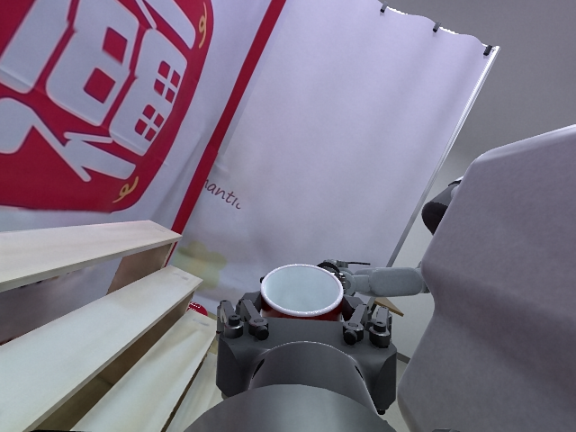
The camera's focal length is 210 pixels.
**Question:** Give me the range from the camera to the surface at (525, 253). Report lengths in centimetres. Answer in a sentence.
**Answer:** From the lens, the surface at (525, 253) is about 18.6 centimetres away.

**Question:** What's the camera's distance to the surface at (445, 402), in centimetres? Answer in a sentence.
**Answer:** The distance between the lens and the surface at (445, 402) is 21.2 centimetres.

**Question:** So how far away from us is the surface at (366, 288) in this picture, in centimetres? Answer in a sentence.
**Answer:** The surface at (366, 288) appears at a camera distance of 53.2 centimetres.

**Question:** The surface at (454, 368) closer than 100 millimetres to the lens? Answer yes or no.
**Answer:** no

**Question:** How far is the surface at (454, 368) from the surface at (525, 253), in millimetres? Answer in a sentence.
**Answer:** The distance separating the surface at (454, 368) and the surface at (525, 253) is roughly 132 millimetres.

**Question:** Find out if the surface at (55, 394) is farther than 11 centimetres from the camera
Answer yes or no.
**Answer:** yes

